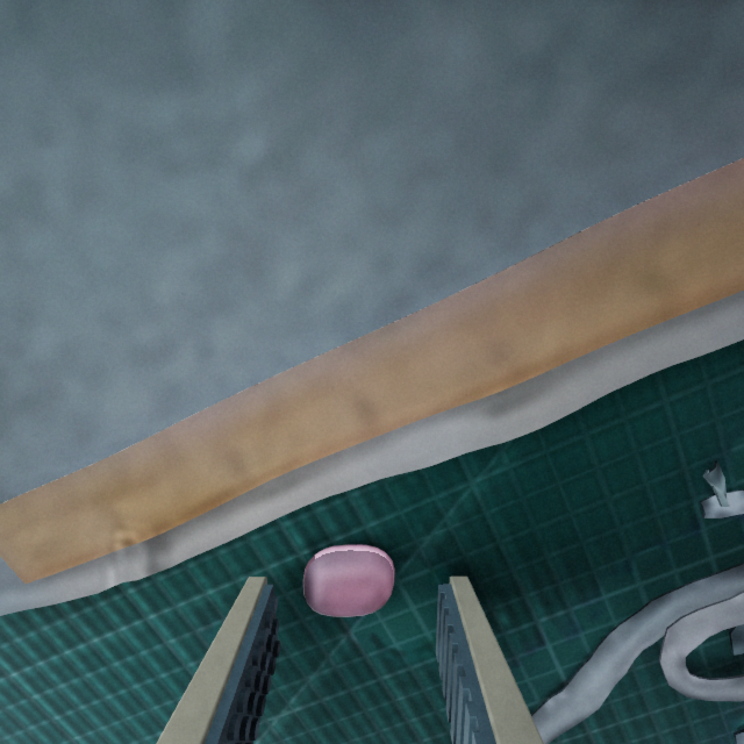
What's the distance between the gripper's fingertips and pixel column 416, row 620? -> about 2.7 centimetres
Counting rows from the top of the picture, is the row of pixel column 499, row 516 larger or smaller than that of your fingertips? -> smaller
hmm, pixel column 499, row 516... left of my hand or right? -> right
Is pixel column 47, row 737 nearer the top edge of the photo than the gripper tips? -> no
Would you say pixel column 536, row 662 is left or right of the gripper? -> right
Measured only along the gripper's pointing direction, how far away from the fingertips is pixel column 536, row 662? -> about 1.6 centimetres
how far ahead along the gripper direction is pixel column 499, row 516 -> about 1.3 centimetres
